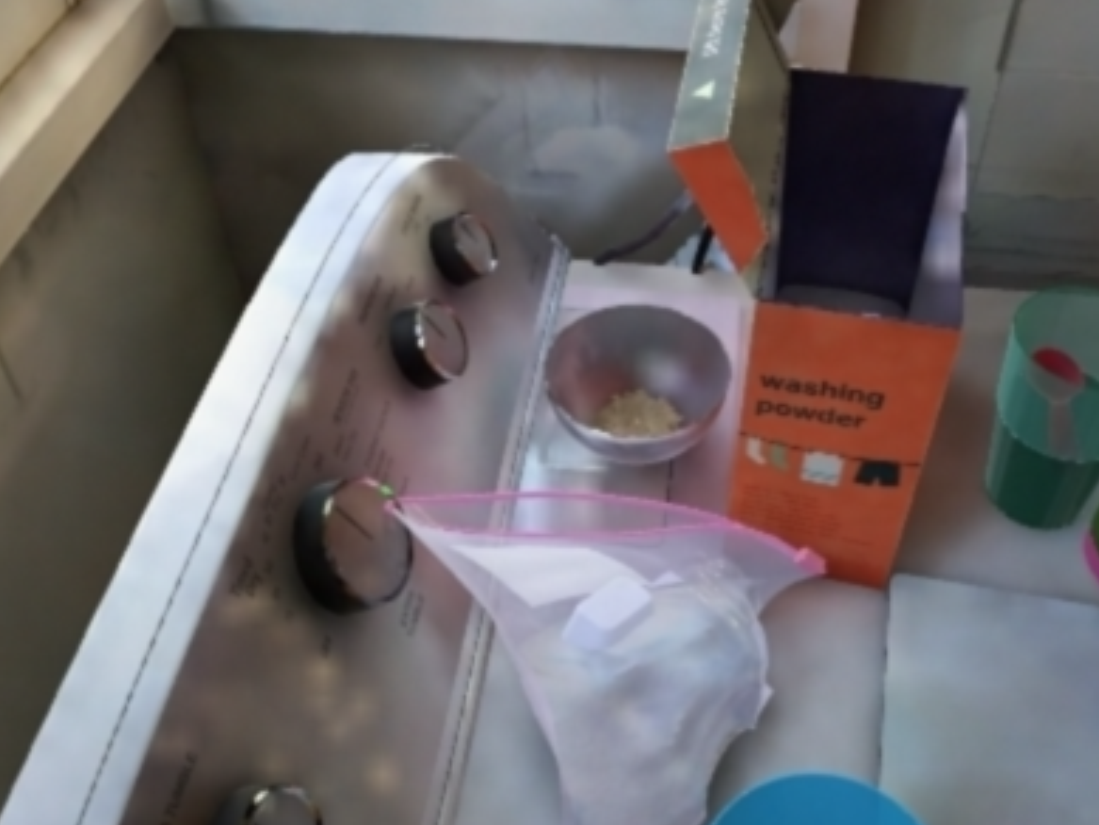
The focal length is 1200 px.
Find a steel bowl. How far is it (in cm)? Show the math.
Position in the image: (577, 354)
Endpoints: (545, 384), (728, 384)
Apparent size = 728 - 545 = 183 px
Physical size ~ 12.0 cm
Depth = focal length * physical size / apparent size = 1200 * 12.0 / 183 = 78.7 cm
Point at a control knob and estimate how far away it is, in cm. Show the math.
Position in the image: (343, 563)
Endpoints: (333, 480), (370, 609)
Apparent size = sqrt((370 - 333)**2 + (609 - 480)**2) = 134 px
Physical size ~ 6.5 cm
Depth = focal length * physical size / apparent size = 1200 * 6.5 / 134 = 58.2 cm
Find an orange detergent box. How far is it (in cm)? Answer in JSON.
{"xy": [806, 476], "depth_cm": 67.2}
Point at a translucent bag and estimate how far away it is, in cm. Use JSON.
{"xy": [659, 710], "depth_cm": 61.3}
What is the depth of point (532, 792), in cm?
63.5
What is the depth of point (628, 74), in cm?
98.0
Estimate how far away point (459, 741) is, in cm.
64.2
